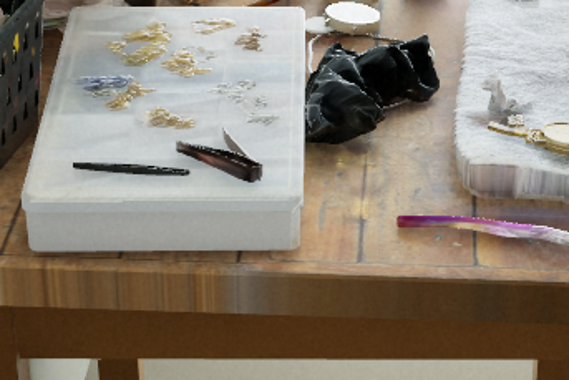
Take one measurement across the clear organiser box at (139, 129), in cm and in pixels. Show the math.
Physical span ≈ 18.1 cm
Endpoints: (38, 129), (303, 129)
Span in the image = 303 − 38 = 265 px
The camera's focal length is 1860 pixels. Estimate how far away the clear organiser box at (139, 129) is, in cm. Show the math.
Depth = focal length × physical span / span in the image = 1860 × 18.1 / 265 = 127.0 cm
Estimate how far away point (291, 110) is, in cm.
131.0
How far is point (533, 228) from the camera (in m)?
1.25
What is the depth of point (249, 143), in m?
1.27
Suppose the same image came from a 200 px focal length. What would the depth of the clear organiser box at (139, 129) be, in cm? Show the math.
Depth = focal length × physical span / span in the image = 200 × 18.1 / 265 = 13.7 cm
